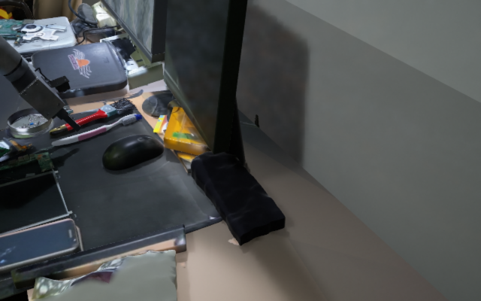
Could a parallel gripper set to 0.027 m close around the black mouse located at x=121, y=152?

Nope.

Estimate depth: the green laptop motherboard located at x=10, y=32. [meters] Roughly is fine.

1.5

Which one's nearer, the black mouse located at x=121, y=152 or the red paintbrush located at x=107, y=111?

black mouse

